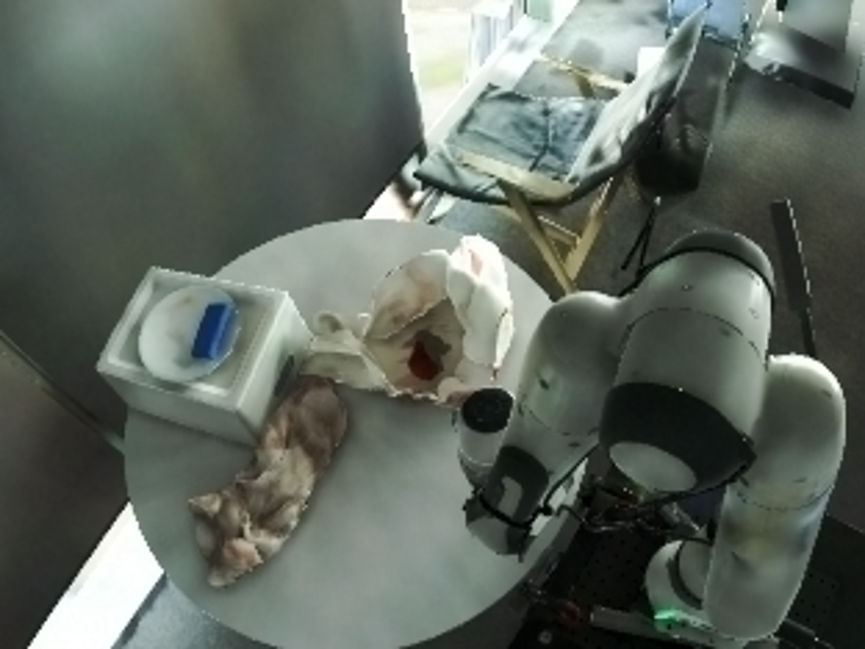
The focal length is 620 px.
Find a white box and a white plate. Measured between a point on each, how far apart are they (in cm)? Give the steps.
White box: pixel (264, 353), depth ≈ 118.5 cm
White plate: pixel (159, 353), depth ≈ 121.2 cm
Difference across the image ≈ 22.7 cm
Depth difference = 121.2 - 118.5 = 2.7 cm
Total distance = √(difference across the image² + depth difference²) = √(22.7² + 2.7²) = 22.9 cm
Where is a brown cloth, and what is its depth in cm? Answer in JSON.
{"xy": [278, 475], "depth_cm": 114.6}
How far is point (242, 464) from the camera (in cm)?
122.1
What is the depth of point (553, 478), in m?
0.594
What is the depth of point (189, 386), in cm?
115.5
